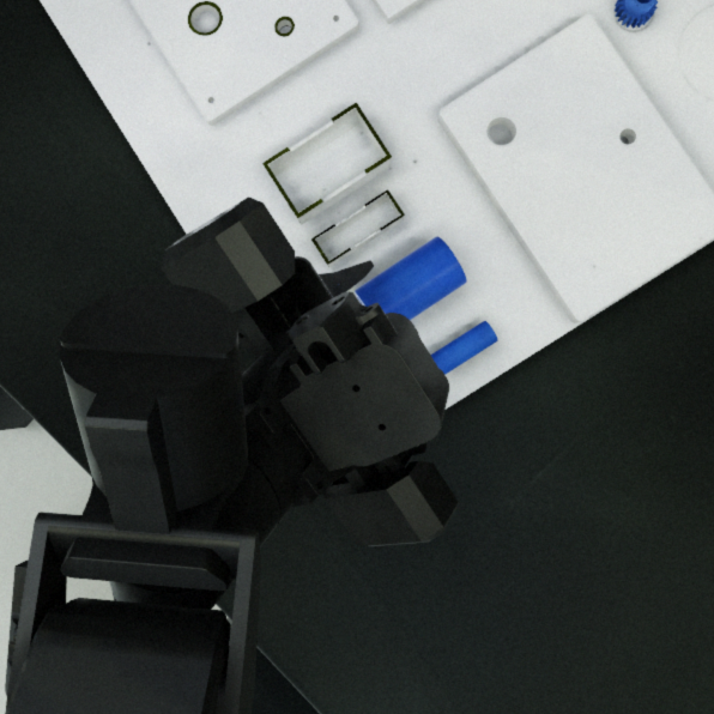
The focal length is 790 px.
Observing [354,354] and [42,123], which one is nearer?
[354,354]

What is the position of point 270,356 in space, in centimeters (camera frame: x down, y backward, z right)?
(0.0, -36.6, -4.0)

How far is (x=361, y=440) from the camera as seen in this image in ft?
1.08

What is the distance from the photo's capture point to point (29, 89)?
0.50 m

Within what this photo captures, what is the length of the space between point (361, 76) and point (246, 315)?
0.20m

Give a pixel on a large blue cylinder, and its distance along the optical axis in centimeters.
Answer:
(415, 283), 45.0 centimeters

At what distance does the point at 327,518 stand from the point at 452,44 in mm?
299

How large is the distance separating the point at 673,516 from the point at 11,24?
0.52 metres

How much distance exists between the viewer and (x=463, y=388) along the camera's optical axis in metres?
0.48

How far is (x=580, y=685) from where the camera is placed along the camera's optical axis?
0.48 metres

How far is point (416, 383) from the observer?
1.021 ft

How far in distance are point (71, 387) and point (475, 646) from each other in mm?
329

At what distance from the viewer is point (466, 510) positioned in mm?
483

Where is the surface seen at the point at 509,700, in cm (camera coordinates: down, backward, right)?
(20.5, -47.8, 9.1)

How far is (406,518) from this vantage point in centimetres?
38.2

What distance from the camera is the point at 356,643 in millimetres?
482

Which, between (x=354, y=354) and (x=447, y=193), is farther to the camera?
(x=447, y=193)

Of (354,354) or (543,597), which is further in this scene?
(543,597)

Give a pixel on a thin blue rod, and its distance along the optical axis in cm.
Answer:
[470, 338], 46.6 cm
